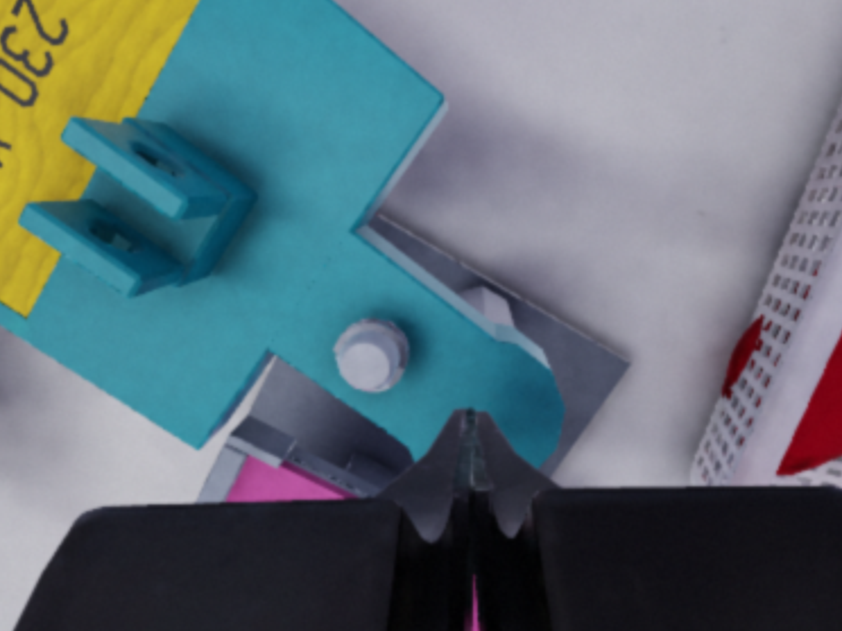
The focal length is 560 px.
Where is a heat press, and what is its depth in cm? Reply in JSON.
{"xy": [216, 177], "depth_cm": 14.3}
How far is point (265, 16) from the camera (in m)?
0.14
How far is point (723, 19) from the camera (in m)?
0.26
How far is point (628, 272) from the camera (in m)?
0.30
